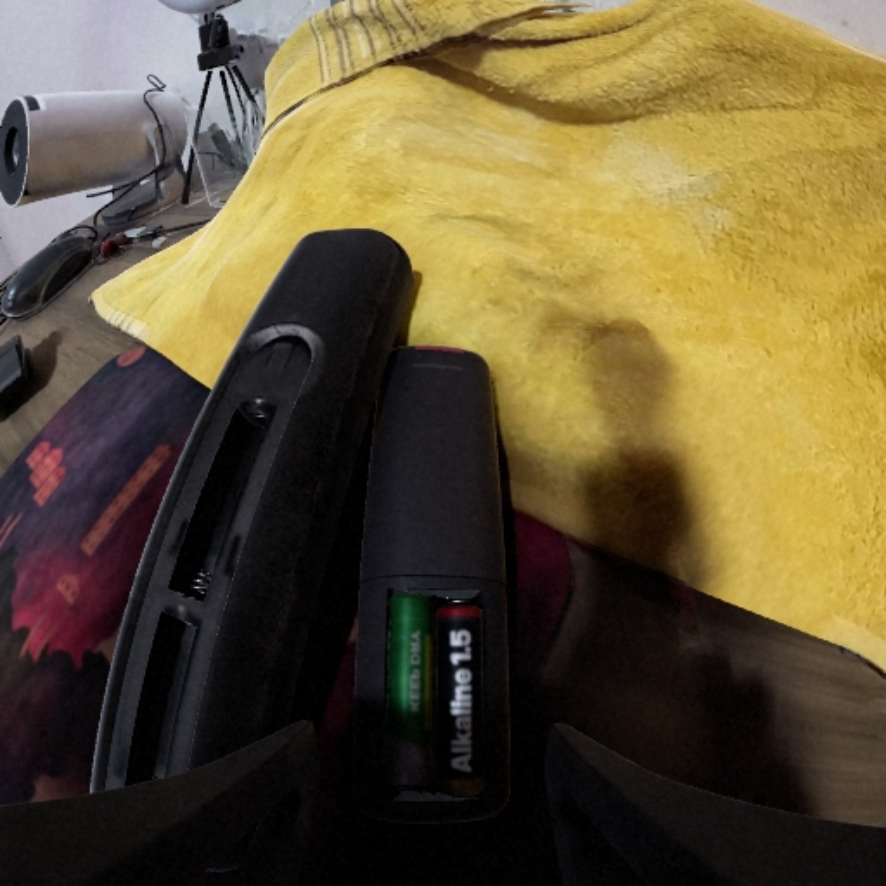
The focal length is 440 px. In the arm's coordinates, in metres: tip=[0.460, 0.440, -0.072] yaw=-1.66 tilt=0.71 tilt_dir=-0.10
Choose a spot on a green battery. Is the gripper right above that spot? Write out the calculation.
Green battery: pixel (405, 705)
Spot straight below the gripper: (431, 750)
Gap right in the image ≈ -0.005 m
Gap up in the image ≈ 0.010 m
Image right, in the arm's axes = (cos(yaw), sin(yaw)) = (cos(-1.66), sin(-1.66)) = (-0.089, -0.996)
Image up, in the arm's axes = (-sin(yaw), cos(yaw)) = (0.996, -0.089)
Move = gap right × image right + gap up × image up = -0.005 × (-0.089, -0.996) + 0.010 × (0.996, -0.089) = (0.010, 0.004) m
Target = tip + move = (0.460, 0.440) + (0.010, 0.004) = (0.470, 0.444) m
Distance to move = √(0.010² + 0.004²) = 0.011 m
Lined up (within 0.02 m)? 0.011 < 0.02, so yes
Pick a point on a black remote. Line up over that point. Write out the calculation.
Black remote: pixel (282, 388)
Spot straight below the gripper: (431, 750)
Gap right in the image ≈ -0.037 m
Gap up in the image ≈ 0.078 m
Image right, in the arm's axes = (cos(yaw), sin(yaw)) = (cos(-1.66), sin(-1.66)) = (-0.089, -0.996)
Image up, in the arm's axes = (-sin(yaw), cos(yaw)) = (0.996, -0.089)
Move = gap right × image right + gap up × image up = -0.037 × (-0.089, -0.996) + 0.078 × (0.996, -0.089) = (0.081, 0.030) m
Target = tip + move = (0.460, 0.440) + (0.081, 0.030) = (0.541, 0.470) m
Distance to move = √(0.081² + 0.030²) = 0.086 m
Lined up already (within 0.02 m)? 0.086 ≥ 0.02, so no
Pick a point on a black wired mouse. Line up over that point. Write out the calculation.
Black wired mouse: pixel (38, 288)
Spot straight below the gripper: (431, 750)
Gap right in the image ≈ -0.305 m
Gap up in the image ≈ 0.233 m
Image right, in the arm's axes = (cos(yaw), sin(yaw)) = (cos(-1.66), sin(-1.66)) = (-0.089, -0.996)
Image up, in the arm's axes = (-sin(yaw), cos(yaw)) = (0.996, -0.089)
Move = gap right × image right + gap up × image up = -0.305 × (-0.089, -0.996) + 0.233 × (0.996, -0.089) = (0.259, 0.283) m
Target = tip + move = (0.460, 0.440) + (0.259, 0.283) = (0.719, 0.723) m
Distance to move = √(0.259² + 0.283²) = 0.384 m
Lined up already (within 0.02 m)? 0.384 ≥ 0.02, so no
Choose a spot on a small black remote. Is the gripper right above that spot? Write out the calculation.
Small black remote: pixel (435, 442)
Spot straight below the gripper: (431, 750)
Gap right in the image ≈ 0.001 m
Gap up in the image ≈ 0.072 m
Image right, in the arm's axes = (cos(yaw), sin(yaw)) = (cos(-1.66), sin(-1.66)) = (-0.089, -0.996)
Image up, in the arm's axes = (-sin(yaw), cos(yaw)) = (0.996, -0.089)
Move = gap right × image right + gap up × image up = 0.001 × (-0.089, -0.996) + 0.072 × (0.996, -0.089) = (0.072, -0.007) m
Target = tip + move = (0.460, 0.440) + (0.072, -0.007) = (0.532, 0.433) m
Distance to move = √(0.072² + (-0.007)²) = 0.072 m
Lined up (within 0.02 m)? 0.072 ≥ 0.02, so no
